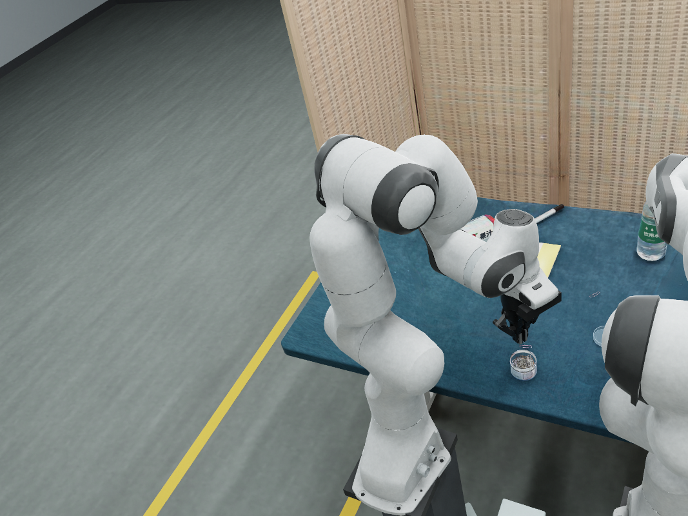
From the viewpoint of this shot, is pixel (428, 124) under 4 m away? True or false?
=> true
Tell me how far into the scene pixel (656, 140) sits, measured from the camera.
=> Pixel (656, 140) appears at a camera distance of 2.01 m.
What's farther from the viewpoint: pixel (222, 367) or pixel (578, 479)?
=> Out of pixel (222, 367) and pixel (578, 479), the one further from the camera is pixel (222, 367).
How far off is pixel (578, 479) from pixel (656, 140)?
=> The distance separating pixel (656, 140) and pixel (578, 479) is roughly 1.07 m.
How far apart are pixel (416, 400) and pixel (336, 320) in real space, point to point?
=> A straight line from pixel (416, 400) to pixel (336, 320) would be 0.24 m long.
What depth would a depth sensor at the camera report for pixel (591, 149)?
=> The photo places pixel (591, 149) at a depth of 2.14 m.
